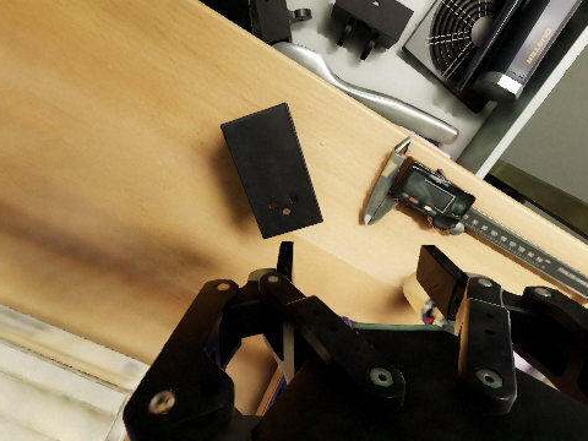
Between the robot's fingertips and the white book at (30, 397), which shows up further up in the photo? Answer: The robot's fingertips are further up in the photo.
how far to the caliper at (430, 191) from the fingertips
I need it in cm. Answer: Something like 10.0 cm.
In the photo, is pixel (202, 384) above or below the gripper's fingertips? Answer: In the photo, pixel (202, 384) is below the gripper's fingertips.
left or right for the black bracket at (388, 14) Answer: Right.
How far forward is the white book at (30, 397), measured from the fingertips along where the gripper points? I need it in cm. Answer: That'd be 2.4 cm.
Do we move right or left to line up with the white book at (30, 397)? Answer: Left.
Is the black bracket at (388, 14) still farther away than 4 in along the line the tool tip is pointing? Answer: Yes.
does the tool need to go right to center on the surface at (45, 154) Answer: No.
